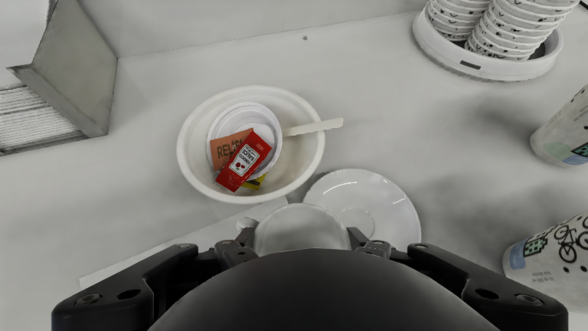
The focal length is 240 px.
**Work out how much the end effector should move sideways and vertically to point at the red sachet near column 254, row 149. Round it.**
5 centimeters to the left, 7 centimeters up

**How far should you strafe to line up with the white round tray near column 456, row 54? Round it.**
25 centimeters to the right

**Tell me the sideways distance I'd have to cover to line up with the grey napkin holder near column 82, row 60. Round it.**
27 centimeters to the left

